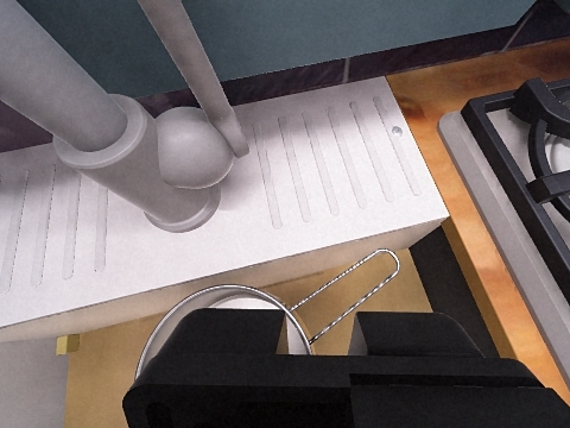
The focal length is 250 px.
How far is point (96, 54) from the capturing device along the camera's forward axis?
0.386 ft

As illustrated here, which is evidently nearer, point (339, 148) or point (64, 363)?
point (339, 148)

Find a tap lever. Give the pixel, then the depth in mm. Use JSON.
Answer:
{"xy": [169, 12], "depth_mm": 76}

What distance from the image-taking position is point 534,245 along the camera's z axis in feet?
0.42

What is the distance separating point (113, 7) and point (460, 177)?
201mm

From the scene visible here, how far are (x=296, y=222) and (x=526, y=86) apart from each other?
169 mm

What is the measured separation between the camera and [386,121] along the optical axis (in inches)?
7.07

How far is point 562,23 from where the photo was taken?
17.5cm

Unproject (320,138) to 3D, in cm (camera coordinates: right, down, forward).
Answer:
(2.8, -5.6, 18.3)

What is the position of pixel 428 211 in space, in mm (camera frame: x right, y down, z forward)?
(96, -2, 154)

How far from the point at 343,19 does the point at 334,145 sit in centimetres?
7.6

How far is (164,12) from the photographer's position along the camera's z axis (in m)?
0.08

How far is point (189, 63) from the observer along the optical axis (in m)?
0.09

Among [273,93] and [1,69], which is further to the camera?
[273,93]

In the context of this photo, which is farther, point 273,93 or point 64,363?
point 64,363

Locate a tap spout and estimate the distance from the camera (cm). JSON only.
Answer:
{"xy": [27, 52], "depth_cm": 7.5}

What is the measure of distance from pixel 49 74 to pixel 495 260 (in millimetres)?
217

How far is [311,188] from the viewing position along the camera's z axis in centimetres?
17.0

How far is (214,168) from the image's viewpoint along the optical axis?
0.411 ft
